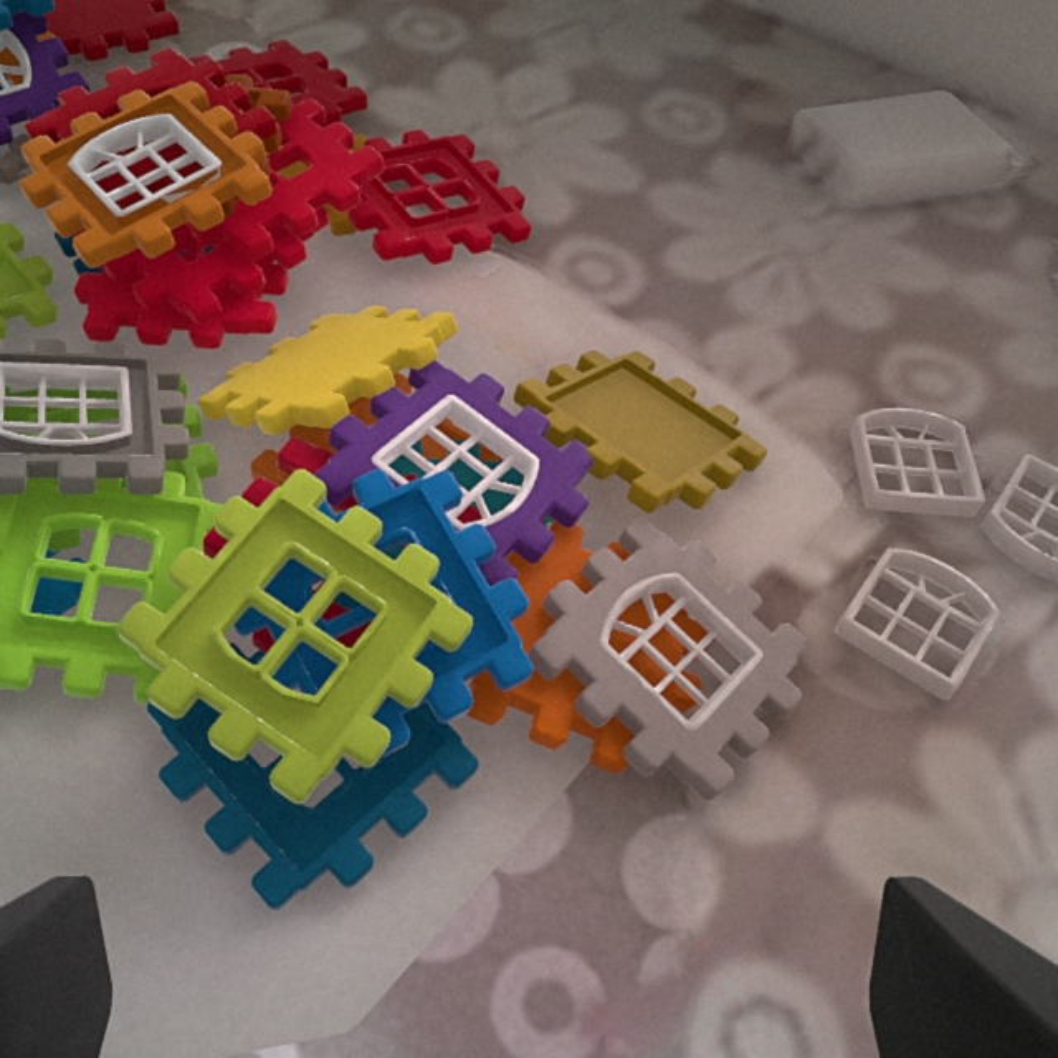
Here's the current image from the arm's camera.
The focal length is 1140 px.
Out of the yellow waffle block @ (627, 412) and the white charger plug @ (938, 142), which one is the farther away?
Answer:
The white charger plug
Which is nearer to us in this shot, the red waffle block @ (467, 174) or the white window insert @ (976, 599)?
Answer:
The white window insert
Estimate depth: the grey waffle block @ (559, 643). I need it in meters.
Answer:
0.243 m
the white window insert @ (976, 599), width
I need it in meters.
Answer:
0.030 m
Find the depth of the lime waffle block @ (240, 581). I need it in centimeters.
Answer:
22.8 cm
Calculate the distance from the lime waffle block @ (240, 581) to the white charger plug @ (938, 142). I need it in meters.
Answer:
0.286 m
